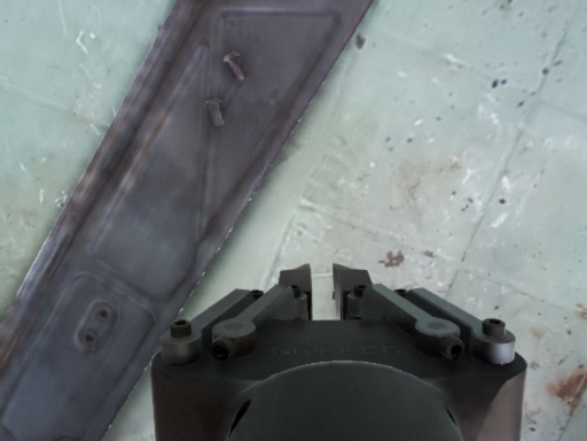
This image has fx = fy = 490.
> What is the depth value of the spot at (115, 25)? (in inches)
9.9
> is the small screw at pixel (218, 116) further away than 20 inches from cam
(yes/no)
no
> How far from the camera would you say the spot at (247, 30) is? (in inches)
9.8
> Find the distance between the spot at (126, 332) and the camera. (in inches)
10.6
